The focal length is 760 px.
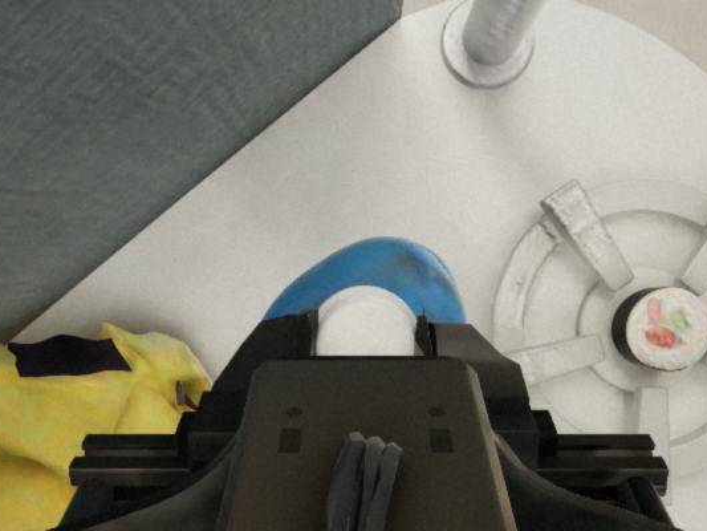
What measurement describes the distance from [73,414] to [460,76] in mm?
214

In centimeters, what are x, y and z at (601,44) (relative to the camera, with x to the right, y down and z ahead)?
(11.1, -9.8, 33.6)

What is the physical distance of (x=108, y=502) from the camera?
0.123 metres

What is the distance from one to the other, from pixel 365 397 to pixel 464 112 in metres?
0.267

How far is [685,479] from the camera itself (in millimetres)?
330

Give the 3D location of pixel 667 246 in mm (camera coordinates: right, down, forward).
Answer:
(138, -8, 332)

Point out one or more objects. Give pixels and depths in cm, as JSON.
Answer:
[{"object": "sushi roll toy", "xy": [677, 316], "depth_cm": 29.5}]

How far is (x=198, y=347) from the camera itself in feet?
1.099

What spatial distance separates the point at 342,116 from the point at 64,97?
0.168m

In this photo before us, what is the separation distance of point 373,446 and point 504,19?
23.3 cm

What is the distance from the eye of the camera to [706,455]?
32.1 cm

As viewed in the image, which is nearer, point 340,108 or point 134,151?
point 134,151

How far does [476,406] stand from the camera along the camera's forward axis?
0.086 metres

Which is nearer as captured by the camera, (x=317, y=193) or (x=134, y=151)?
(x=134, y=151)

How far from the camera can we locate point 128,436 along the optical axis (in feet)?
0.434

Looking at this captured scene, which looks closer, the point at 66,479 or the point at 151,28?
the point at 151,28

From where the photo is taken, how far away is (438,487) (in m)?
0.073

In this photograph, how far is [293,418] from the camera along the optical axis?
83mm
